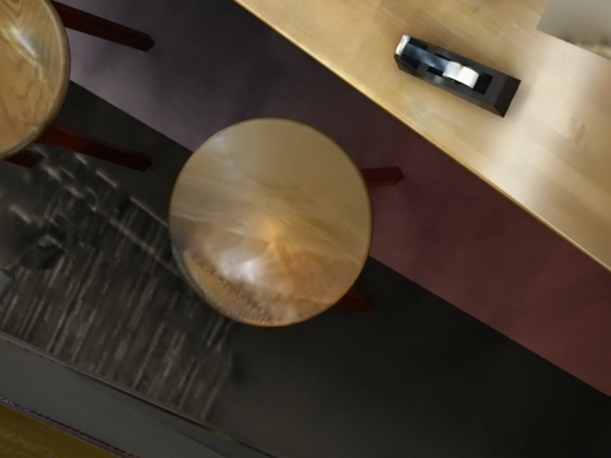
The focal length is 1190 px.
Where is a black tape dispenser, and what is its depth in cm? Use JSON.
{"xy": [463, 72], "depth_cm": 146.3}
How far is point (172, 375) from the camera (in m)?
2.56
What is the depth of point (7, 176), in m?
2.65
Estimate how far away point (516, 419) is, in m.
2.42
